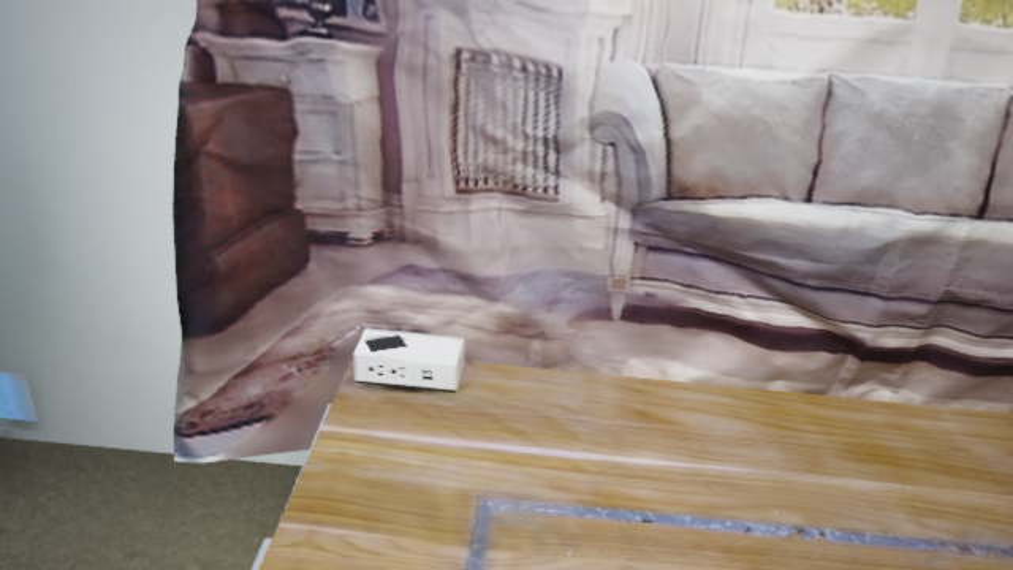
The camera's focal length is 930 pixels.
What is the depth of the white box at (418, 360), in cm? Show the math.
Real span: about 14.6 cm
Edge pixels: (353, 354), (463, 365)
Span in the image = sqrt((463 - 353)^2 + (365 - 354)^2) = 111 px
Depth = focal length * real span / span in the image = 930 * 14.6 / 111 = 122.3 cm
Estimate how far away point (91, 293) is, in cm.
217.8
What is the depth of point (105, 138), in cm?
198.0
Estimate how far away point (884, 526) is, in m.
1.063
